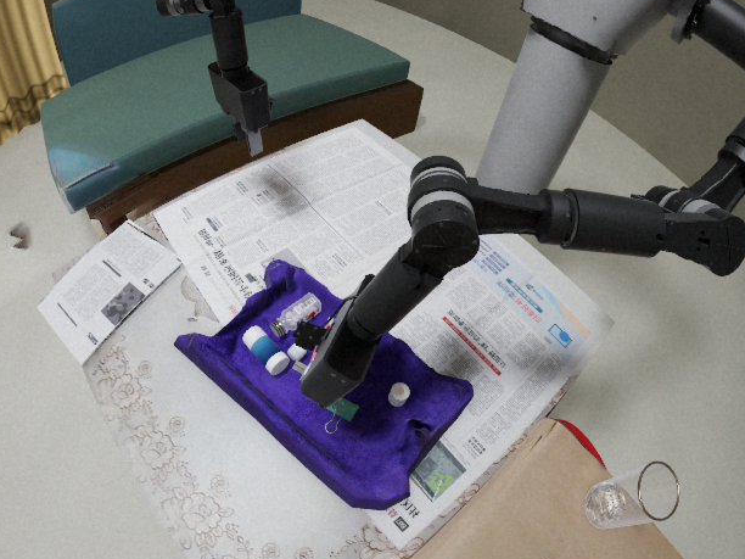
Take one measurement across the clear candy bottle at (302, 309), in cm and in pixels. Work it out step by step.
Actual size ≈ 7.1 cm
Edge pixels: (282, 324), (318, 299)
Size in pixels = √((318 - 282)² + (324 - 299)²) = 44 px
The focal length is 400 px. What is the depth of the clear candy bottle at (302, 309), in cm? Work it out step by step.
Depth = focal length · actual size / size in pixels = 400 · 7.1 / 44 = 64.5 cm
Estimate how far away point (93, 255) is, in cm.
66.3
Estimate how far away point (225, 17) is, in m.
0.405
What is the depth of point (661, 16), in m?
0.432
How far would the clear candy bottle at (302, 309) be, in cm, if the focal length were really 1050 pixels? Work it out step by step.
Depth = focal length · actual size / size in pixels = 1050 · 7.1 / 44 = 169.4 cm
